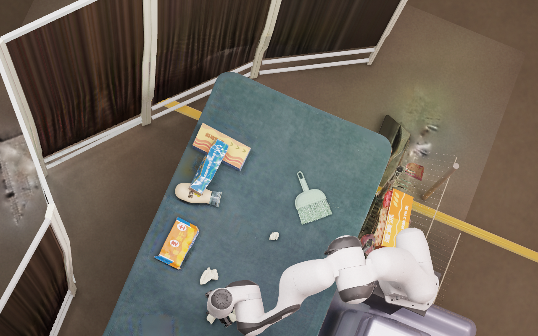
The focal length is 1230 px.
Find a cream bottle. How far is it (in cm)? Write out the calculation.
Location: (183, 187)
Edges: (175, 188), (209, 199)
Apparent size = sqrt((209 - 175)**2 + (199 - 188)**2) = 36 px
Real size ~ 13.0 cm
Distance = focal length * real size / apparent size = 1230 * 13.0 / 36 = 444.2 cm
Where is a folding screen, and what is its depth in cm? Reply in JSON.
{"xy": [80, 64], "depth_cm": 405.2}
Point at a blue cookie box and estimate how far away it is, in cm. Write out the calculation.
Location: (210, 163)
Edges: (194, 192), (222, 141)
Apparent size = sqrt((222 - 194)**2 + (192 - 141)**2) = 58 px
Real size ~ 21.1 cm
Distance = focal length * real size / apparent size = 1230 * 21.1 / 58 = 447.5 cm
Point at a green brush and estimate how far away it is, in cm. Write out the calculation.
Location: (307, 198)
Edges: (295, 200), (321, 190)
Apparent size = sqrt((321 - 295)**2 + (200 - 190)**2) = 28 px
Real size ~ 10.4 cm
Distance = focal length * real size / apparent size = 1230 * 10.4 / 28 = 456.9 cm
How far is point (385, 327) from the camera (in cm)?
439.6
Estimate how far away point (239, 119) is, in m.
4.556
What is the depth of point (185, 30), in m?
4.266
